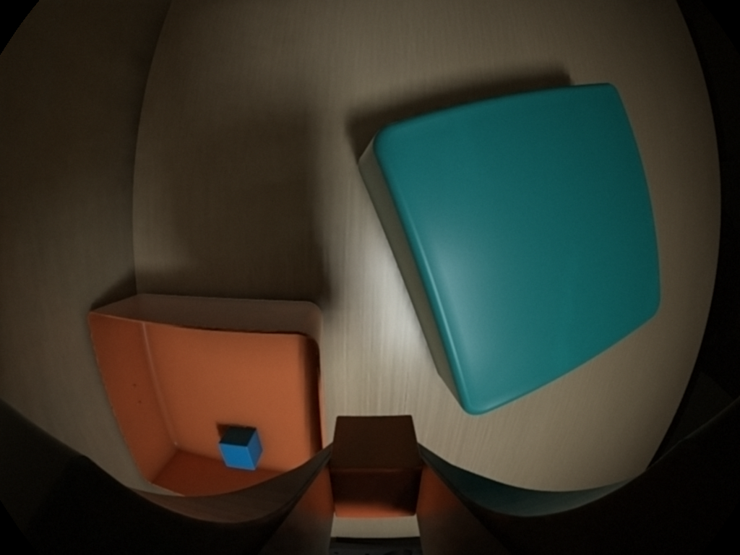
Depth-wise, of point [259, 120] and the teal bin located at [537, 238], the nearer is the teal bin located at [537, 238].
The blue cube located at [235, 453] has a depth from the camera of 8 in.
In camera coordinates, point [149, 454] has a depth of 8 in.
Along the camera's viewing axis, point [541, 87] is 7 in out.
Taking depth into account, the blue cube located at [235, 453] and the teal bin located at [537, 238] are 11 in apart.
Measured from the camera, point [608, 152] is 5 in away.
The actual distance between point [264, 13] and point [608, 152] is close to 11 in.
